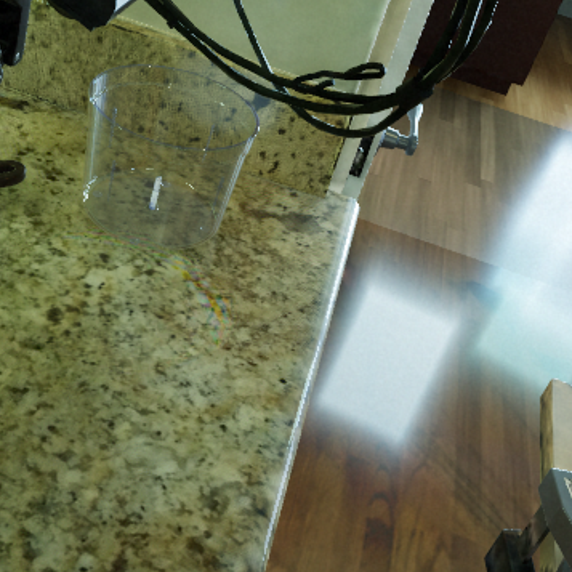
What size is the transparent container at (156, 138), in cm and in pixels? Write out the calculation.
Real size ≈ 12.1 cm
Opposite edges: (86, 133), (235, 183)
Size in the image = √((235 − 86)² + (183 − 133)²) = 157 px
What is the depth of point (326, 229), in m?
0.772
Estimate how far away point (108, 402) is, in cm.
53.8
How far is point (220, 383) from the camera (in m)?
0.577
